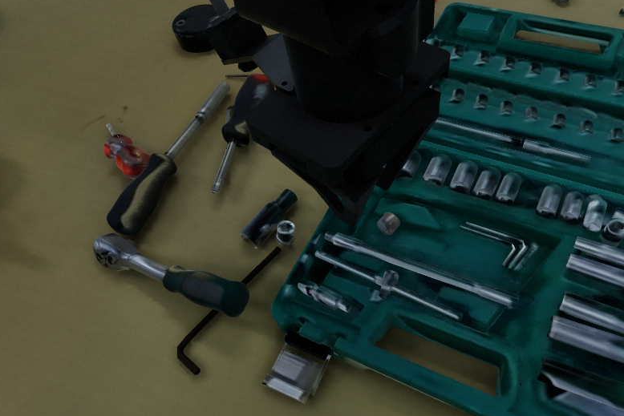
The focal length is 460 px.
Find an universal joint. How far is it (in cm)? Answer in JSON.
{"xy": [305, 287], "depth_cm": 32.2}
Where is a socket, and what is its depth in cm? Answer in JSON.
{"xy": [463, 181], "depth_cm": 35.2}
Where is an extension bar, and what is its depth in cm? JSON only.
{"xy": [338, 238], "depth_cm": 33.7}
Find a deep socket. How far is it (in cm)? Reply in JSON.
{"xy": [601, 345], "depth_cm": 27.5}
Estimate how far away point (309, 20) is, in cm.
17.3
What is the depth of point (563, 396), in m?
0.27
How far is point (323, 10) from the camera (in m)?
0.17
